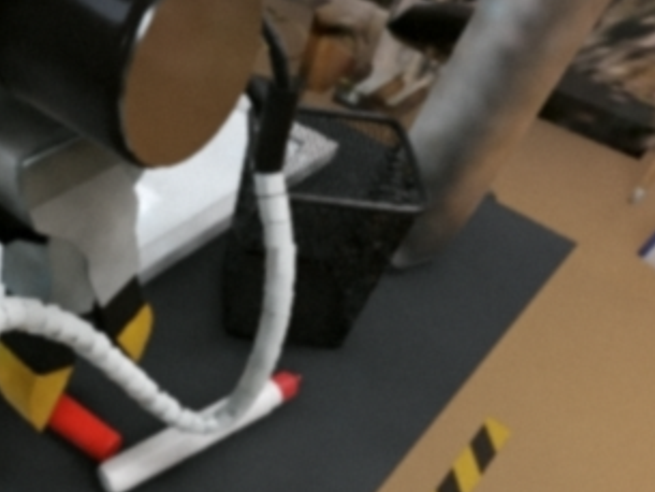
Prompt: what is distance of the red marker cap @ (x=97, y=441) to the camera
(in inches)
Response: Somewhere near 10.4 inches.

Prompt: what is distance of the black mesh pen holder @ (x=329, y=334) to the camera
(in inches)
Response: Somewhere near 14.9 inches.

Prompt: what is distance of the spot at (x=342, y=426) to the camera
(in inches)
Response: Somewhere near 13.1 inches.

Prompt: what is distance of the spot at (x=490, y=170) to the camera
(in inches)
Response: Somewhere near 15.8 inches.

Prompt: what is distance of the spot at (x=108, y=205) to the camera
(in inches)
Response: Somewhere near 7.6 inches.

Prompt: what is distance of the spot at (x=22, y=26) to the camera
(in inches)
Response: Somewhere near 5.4 inches.

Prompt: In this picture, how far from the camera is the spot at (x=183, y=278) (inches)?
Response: I'd say 15.0 inches.

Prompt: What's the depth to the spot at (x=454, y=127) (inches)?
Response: Roughly 15.0 inches from the viewpoint.

